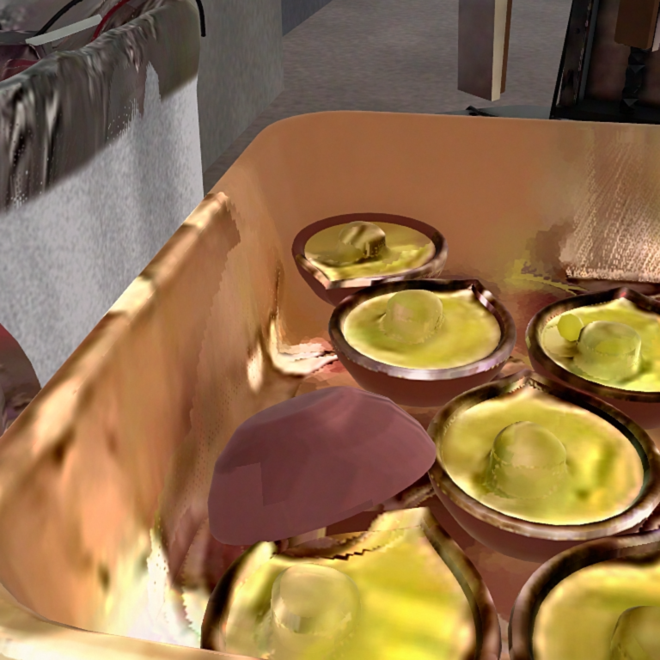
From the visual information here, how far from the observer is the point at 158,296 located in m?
0.252

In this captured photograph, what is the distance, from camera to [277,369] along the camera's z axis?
1.089 ft

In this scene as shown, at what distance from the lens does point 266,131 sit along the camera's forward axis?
14.81 inches

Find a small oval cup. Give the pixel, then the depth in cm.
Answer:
(423,339), 30.5 cm

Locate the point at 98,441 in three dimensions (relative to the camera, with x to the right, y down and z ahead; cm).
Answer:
(-5.9, 2.8, 21.2)

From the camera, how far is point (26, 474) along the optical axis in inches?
7.24

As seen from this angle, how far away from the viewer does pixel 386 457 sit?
0.219 metres

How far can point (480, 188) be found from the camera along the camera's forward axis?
396 mm

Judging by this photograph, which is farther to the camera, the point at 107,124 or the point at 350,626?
the point at 107,124

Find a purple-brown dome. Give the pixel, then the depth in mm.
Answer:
(348, 443), 218 mm

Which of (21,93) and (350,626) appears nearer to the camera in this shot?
(350,626)

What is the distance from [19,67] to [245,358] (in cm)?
42.8

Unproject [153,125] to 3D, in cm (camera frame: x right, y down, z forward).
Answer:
(-14.1, -16.4, 66.7)

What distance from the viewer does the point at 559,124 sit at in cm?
38.2

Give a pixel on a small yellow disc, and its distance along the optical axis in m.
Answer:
(572, 326), 0.298 m

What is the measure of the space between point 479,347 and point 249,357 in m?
0.086

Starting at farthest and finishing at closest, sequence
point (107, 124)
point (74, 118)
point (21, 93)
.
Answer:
point (107, 124), point (74, 118), point (21, 93)

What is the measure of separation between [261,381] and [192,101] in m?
0.481

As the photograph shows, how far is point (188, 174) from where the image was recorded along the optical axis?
0.752 meters

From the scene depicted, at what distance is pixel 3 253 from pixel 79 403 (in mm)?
331
